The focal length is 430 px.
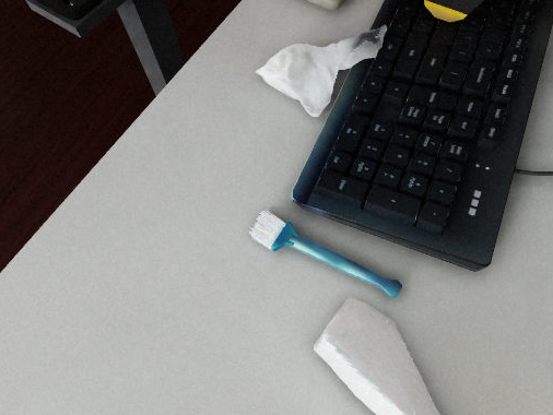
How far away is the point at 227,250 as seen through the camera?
314mm

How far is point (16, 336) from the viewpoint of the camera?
29.3 centimetres

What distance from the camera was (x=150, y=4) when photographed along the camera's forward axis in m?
0.52

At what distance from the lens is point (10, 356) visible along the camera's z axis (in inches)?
11.29

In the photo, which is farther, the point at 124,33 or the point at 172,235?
the point at 124,33

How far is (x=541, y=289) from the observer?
28.6 cm

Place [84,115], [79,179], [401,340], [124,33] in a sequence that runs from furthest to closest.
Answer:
1. [124,33]
2. [84,115]
3. [79,179]
4. [401,340]

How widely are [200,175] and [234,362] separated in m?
0.15

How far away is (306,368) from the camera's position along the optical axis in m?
0.27

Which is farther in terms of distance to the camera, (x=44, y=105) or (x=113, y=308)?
(x=44, y=105)

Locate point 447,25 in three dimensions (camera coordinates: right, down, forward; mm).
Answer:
(147, -157, 377)

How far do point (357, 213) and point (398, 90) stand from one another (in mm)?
114

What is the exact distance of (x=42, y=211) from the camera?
3.961 ft

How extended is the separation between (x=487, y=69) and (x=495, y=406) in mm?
253

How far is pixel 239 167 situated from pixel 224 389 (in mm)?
168

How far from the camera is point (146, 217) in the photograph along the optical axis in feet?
1.09

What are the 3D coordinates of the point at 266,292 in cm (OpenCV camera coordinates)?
(-0.7, 6.0, 29.7)
